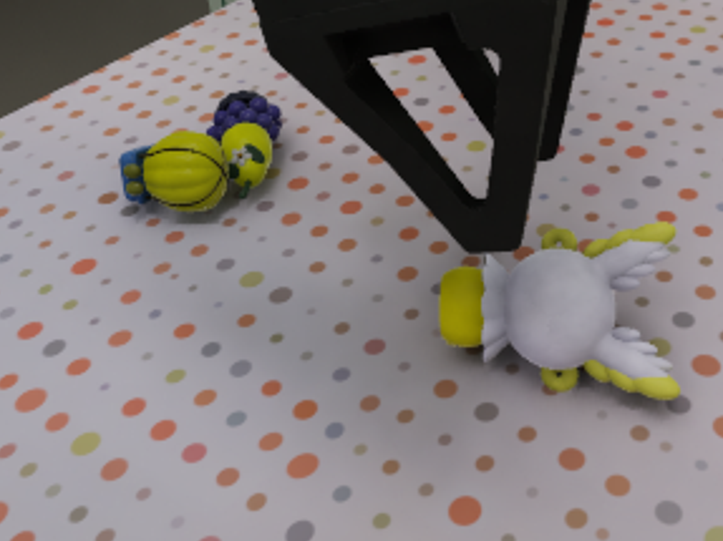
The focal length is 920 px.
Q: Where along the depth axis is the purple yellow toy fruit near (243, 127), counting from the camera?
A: 39.6 cm.
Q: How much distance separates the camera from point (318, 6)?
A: 19.1 cm.
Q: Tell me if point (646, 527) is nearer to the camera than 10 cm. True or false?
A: False.
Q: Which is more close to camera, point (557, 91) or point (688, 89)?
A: Point (557, 91).
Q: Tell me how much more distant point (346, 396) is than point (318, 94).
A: 9.4 cm.
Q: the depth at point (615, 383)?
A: 28.6 cm.
